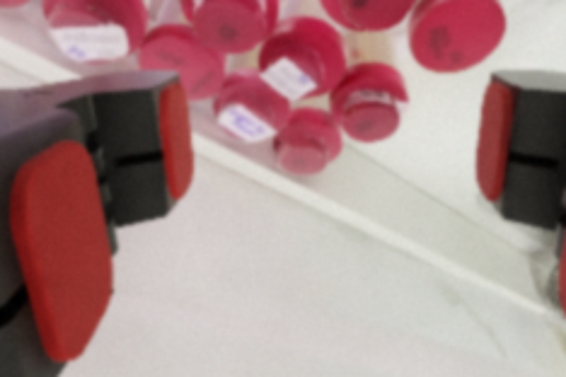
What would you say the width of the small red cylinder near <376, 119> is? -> ~3.7 cm
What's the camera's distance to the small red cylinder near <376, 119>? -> ~30.2 cm
